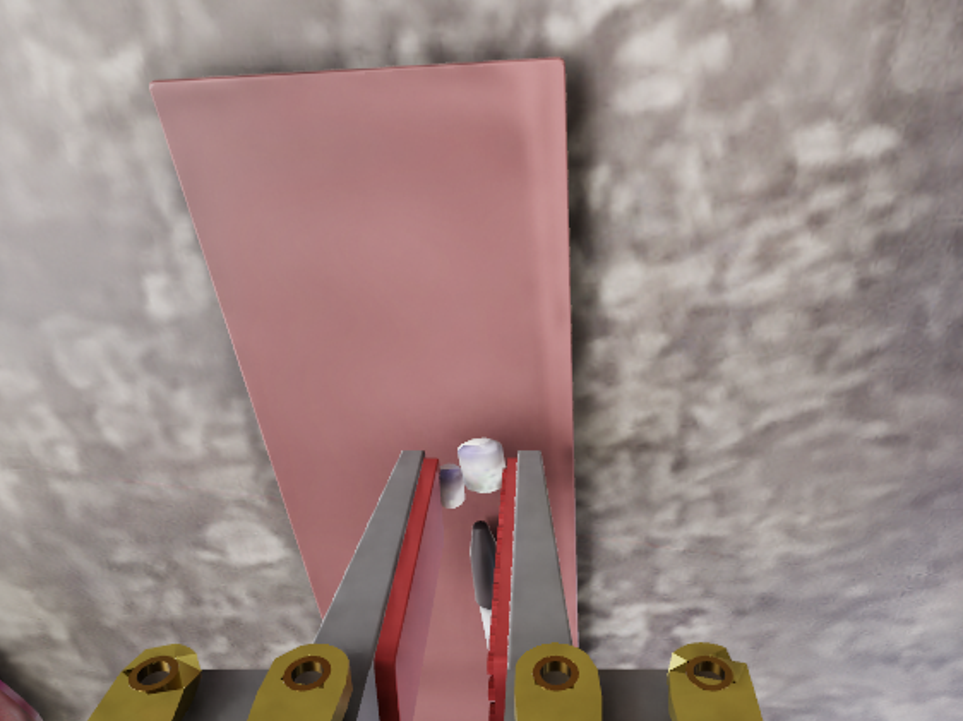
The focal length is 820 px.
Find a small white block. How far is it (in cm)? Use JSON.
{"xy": [484, 464], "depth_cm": 16.2}
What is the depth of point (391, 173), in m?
0.144
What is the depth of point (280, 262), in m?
0.154
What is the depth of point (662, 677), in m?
0.111
